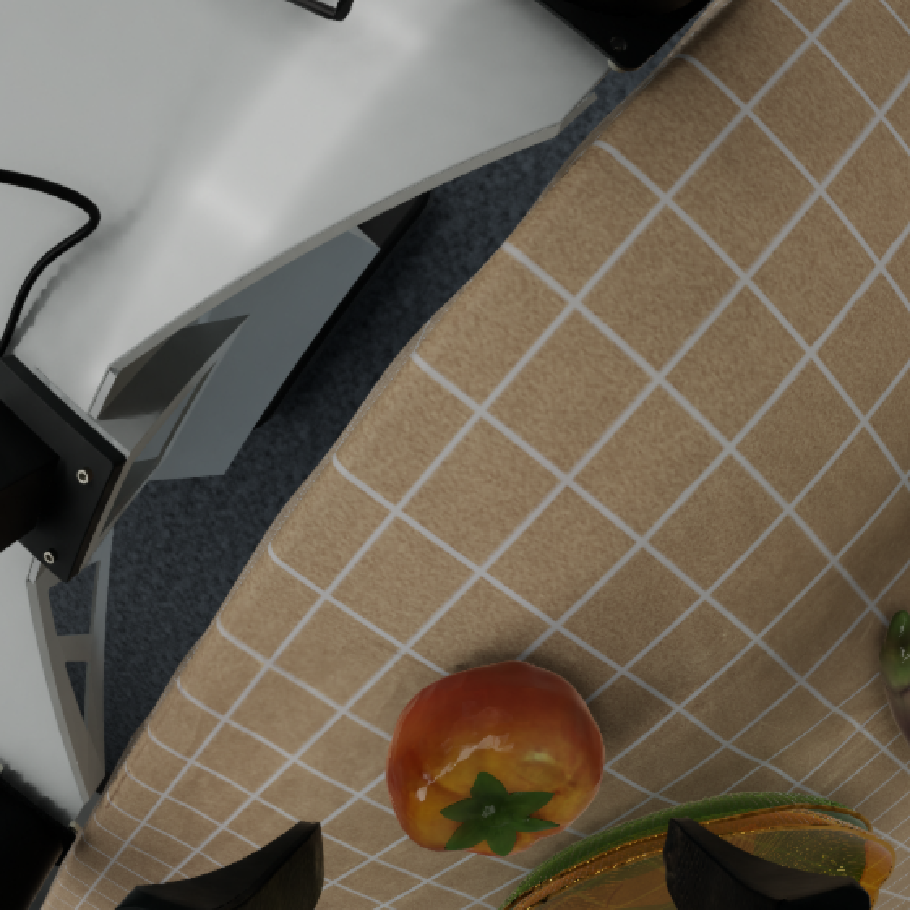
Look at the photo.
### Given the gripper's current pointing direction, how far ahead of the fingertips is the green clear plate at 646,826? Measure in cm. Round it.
It's 9 cm.

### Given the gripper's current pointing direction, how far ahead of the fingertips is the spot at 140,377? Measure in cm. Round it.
It's 9 cm.

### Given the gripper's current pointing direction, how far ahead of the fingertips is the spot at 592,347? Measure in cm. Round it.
It's 4 cm.

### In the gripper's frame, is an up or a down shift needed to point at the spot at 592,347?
It's up.

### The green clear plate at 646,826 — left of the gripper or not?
No.

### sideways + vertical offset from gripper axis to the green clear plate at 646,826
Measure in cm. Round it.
You'd move 8 cm right and 5 cm down.

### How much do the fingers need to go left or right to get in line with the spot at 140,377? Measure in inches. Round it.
Roughly 6 in left.

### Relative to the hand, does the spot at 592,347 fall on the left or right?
My answer: right.

